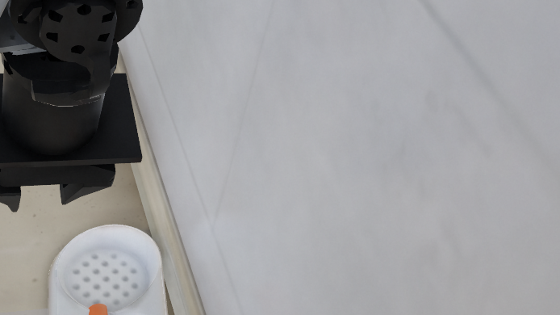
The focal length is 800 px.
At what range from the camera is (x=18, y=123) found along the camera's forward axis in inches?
17.58

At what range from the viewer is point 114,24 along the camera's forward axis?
0.374 meters

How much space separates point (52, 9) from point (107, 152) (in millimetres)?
137

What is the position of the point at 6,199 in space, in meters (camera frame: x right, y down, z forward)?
(-0.169, 0.026, 0.489)

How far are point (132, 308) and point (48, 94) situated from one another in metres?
0.316

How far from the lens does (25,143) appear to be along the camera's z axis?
457 millimetres

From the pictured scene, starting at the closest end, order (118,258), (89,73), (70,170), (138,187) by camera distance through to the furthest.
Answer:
1. (89,73)
2. (70,170)
3. (118,258)
4. (138,187)

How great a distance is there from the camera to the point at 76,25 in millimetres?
363

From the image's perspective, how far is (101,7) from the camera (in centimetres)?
35.9

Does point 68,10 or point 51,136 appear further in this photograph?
point 51,136

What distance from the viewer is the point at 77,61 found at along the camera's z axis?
0.384 meters

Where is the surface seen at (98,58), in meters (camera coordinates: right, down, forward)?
(-0.088, -0.048, 0.386)

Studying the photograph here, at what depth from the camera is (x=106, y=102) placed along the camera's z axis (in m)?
0.497

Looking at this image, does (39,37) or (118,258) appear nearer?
(39,37)

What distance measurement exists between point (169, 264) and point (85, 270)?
76 mm

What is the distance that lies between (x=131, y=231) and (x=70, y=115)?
0.310 meters

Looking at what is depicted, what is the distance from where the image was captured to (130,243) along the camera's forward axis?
73.6 centimetres

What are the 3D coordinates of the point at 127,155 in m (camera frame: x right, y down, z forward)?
(-0.092, -0.001, 0.480)

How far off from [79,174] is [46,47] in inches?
5.06

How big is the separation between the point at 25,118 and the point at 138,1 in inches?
4.33

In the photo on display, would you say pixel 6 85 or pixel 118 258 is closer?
pixel 6 85

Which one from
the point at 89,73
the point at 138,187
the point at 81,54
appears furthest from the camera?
the point at 138,187

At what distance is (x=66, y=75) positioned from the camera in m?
0.417
